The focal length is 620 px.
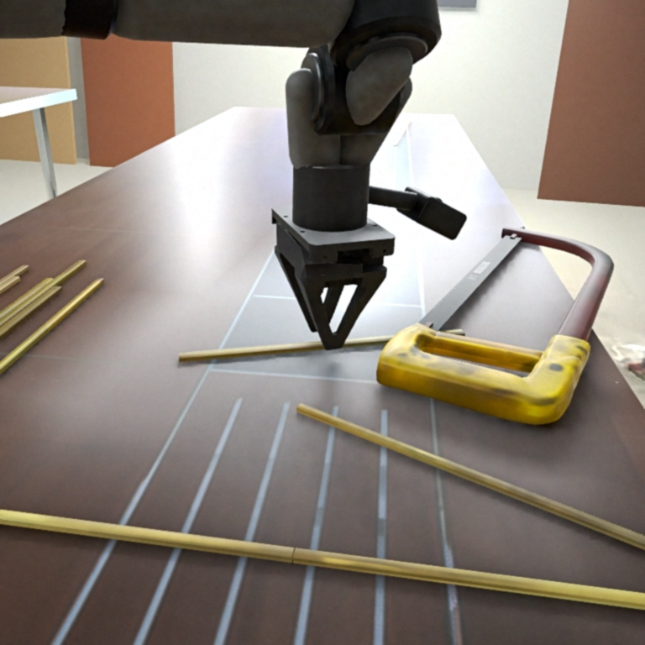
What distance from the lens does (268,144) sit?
54.48 inches

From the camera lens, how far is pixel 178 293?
0.613m

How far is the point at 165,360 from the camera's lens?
1.613 feet

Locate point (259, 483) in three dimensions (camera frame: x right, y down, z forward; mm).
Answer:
(-37, 94, 363)

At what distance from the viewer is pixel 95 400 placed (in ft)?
1.439

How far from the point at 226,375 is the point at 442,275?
30.0 centimetres

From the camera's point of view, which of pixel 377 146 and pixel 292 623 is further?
pixel 377 146

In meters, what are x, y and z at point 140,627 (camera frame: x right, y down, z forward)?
(-0.080, 0.135, 0.275)

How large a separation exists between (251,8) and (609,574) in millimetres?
327

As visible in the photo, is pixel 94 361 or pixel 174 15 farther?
pixel 94 361

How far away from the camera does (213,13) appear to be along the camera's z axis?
0.957ft

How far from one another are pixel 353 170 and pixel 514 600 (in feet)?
0.928

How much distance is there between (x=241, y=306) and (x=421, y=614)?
0.361 meters

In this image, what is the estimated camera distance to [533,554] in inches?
12.56

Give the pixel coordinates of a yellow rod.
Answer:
(558,510)

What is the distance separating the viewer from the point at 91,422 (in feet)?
1.357

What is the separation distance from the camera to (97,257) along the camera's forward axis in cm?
70.1

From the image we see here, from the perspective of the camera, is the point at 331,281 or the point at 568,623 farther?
the point at 331,281

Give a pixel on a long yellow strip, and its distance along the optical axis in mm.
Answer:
(49, 526), 323 mm
